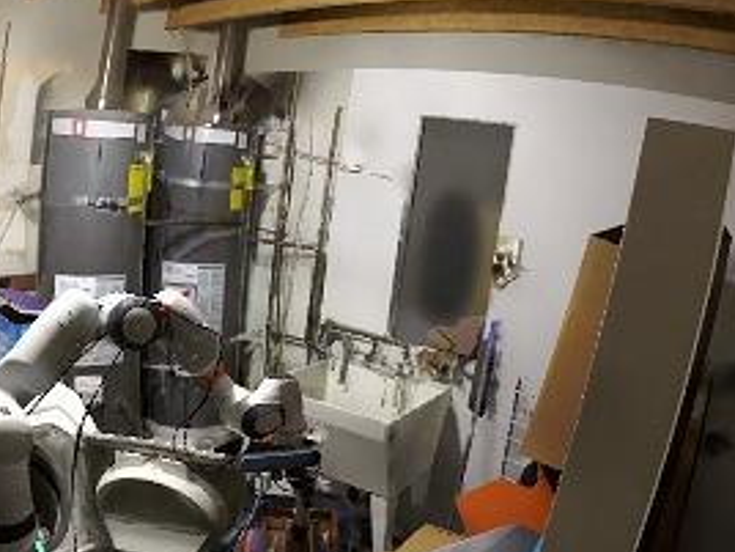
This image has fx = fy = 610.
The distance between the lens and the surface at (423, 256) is 9 ft.
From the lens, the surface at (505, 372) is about 8 ft away.
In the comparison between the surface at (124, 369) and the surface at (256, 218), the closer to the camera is the surface at (124, 369).
